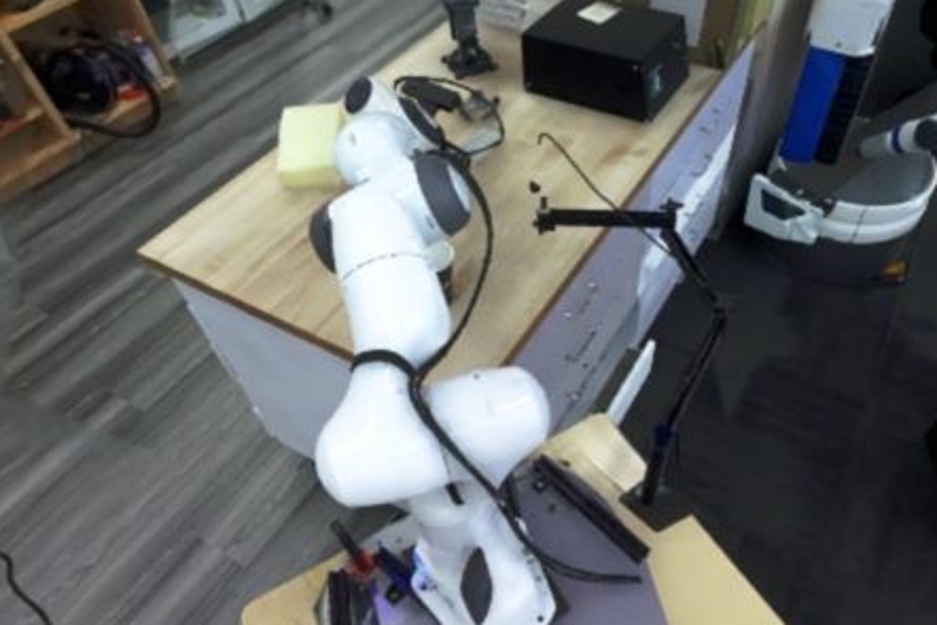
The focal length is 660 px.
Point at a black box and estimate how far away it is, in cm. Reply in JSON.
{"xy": [560, 62], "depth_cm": 156.5}
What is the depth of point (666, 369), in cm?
222.4
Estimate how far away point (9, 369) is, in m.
2.294
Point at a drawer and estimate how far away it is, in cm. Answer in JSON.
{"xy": [670, 172], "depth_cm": 167.9}
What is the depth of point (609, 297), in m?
1.614
